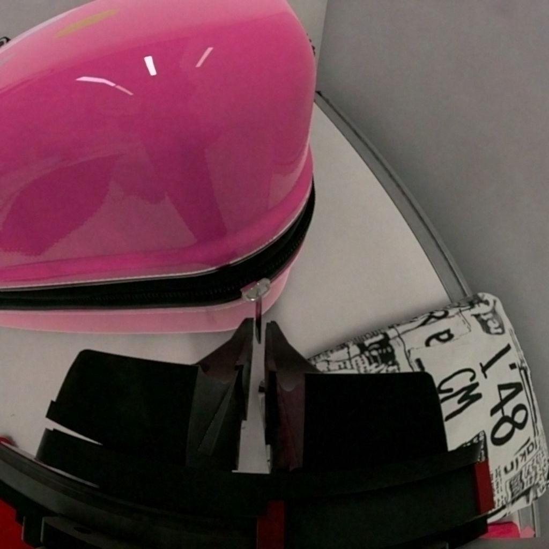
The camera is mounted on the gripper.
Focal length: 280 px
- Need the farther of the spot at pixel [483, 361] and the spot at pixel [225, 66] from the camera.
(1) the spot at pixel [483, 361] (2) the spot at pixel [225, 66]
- (1) the spot at pixel [483, 361]
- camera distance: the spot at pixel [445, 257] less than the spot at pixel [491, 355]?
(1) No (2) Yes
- (1) No
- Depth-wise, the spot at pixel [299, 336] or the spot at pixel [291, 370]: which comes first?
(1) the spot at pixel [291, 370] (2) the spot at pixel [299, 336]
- (1) the spot at pixel [291, 370]
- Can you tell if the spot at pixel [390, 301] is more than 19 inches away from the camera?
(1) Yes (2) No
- (2) No
